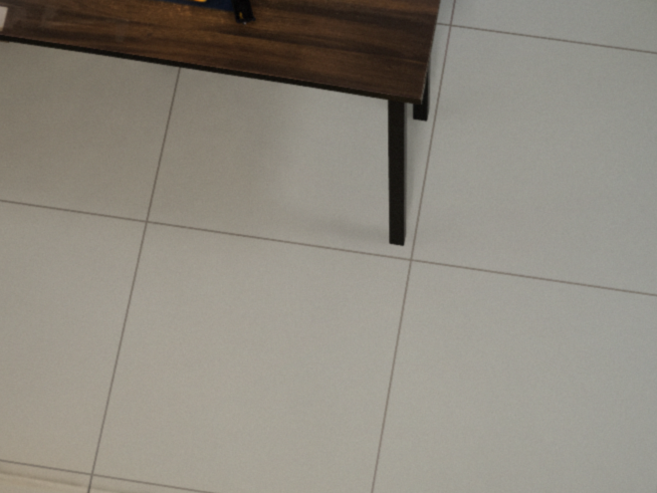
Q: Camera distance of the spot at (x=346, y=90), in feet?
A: 15 feet, roughly.
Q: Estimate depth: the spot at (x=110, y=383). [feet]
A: Roughly 17 feet from the viewpoint.
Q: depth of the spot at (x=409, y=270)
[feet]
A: The spot at (x=409, y=270) sits about 17 feet away.
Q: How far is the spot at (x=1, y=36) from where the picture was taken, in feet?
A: 15 feet.
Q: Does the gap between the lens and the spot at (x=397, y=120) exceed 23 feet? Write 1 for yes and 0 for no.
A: 0
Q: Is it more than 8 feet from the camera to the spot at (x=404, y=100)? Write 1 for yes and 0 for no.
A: 1
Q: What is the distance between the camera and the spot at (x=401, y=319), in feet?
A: Maybe 17 feet.
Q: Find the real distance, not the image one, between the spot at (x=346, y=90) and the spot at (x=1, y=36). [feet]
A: Roughly 2 feet.
